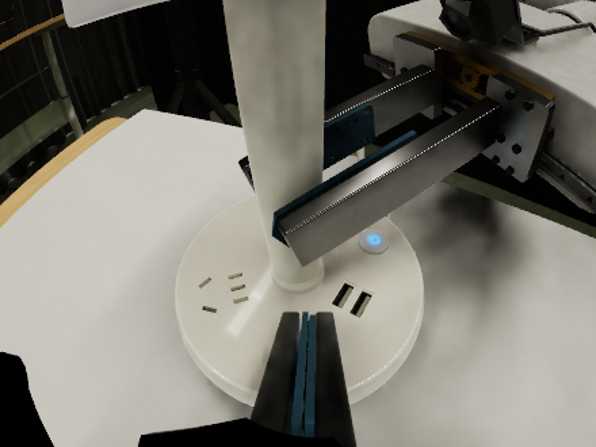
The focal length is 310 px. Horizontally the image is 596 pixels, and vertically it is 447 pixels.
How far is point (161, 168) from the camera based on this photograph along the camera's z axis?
0.798 ft

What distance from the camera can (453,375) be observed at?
123 millimetres

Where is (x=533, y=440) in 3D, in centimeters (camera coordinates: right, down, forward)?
(11.1, 10.8, 9.0)

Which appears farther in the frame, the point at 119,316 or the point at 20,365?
the point at 119,316

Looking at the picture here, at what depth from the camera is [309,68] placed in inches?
2.43

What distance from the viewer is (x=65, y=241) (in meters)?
0.19

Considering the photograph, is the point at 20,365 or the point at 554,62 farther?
the point at 554,62

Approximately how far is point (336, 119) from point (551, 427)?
0.596ft

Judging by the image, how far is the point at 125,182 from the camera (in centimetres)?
23.4

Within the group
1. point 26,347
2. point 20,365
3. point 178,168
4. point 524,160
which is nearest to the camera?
point 20,365

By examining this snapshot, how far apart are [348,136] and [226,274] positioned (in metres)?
0.08

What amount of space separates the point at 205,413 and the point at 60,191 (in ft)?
0.81

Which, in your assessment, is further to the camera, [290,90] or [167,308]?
[167,308]

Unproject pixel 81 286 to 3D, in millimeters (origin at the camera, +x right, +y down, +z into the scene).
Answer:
(-142, 42, 164)

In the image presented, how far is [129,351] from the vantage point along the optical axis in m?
0.14

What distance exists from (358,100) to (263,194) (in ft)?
0.18

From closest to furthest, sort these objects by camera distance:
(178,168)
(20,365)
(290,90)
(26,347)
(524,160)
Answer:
(20,365), (290,90), (524,160), (26,347), (178,168)

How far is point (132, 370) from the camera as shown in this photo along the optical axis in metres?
0.13

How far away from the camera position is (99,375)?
0.13 meters

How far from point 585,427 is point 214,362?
0.633 feet

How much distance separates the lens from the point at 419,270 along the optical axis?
0.13 metres

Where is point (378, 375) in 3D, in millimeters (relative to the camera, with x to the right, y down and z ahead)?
(29, 57, 101)

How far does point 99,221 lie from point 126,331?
4.01 inches
